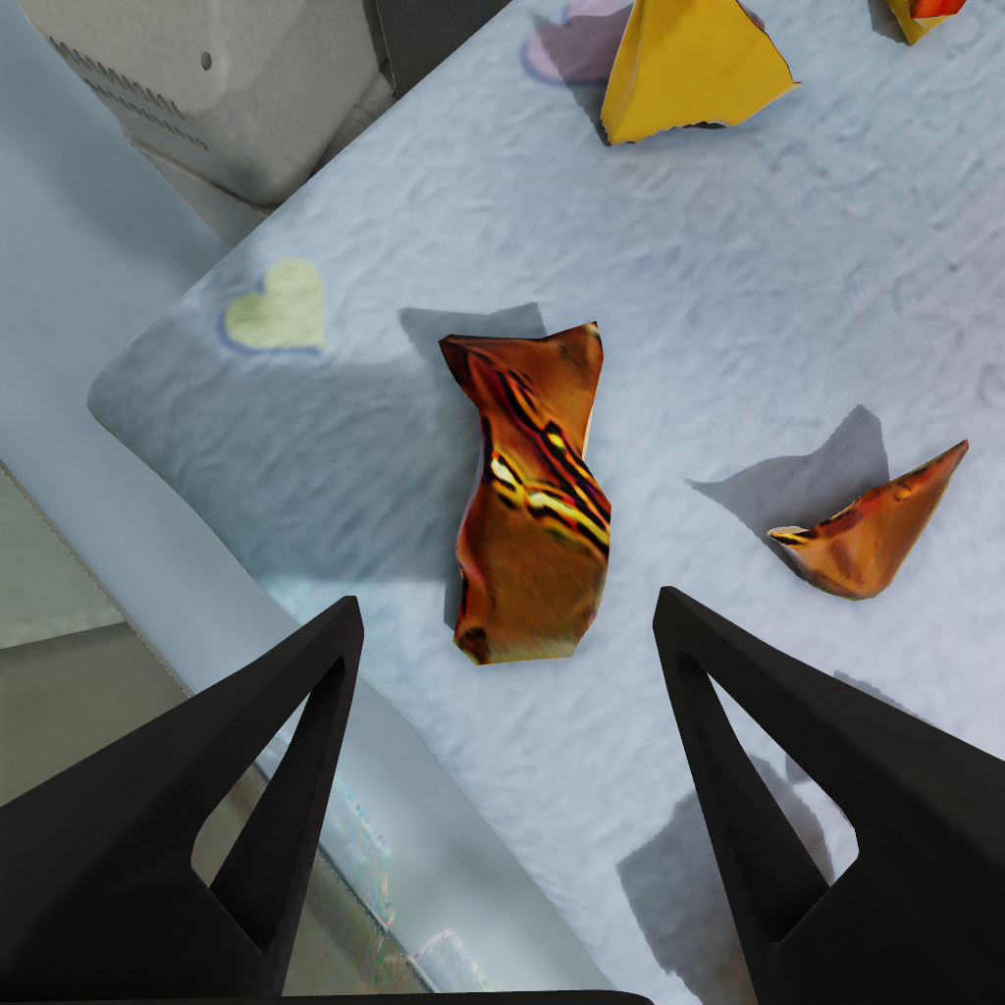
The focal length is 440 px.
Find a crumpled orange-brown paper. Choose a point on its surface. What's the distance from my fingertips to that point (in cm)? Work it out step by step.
Where the fingertips would meet: pixel (507, 611), depth ≈ 11.3 cm
Crumpled orange-brown paper: pixel (528, 492), depth ≈ 13.0 cm
Ahead = object depth - fingertip depth = 13.0 - 11.3 = 1.7 cm
Right of the fingertips ≈ 0.6 cm
Down from the fingertips ≈ -3.1 cm
Straight-line distance = sqrt(ahead^2 + right^2 + down^2) = sqrt(1.7^2 + 0.6^2 + (-3.1)^2) = 3.6 cm
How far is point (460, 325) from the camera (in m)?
0.170
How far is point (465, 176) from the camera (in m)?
0.176
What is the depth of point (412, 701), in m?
0.167
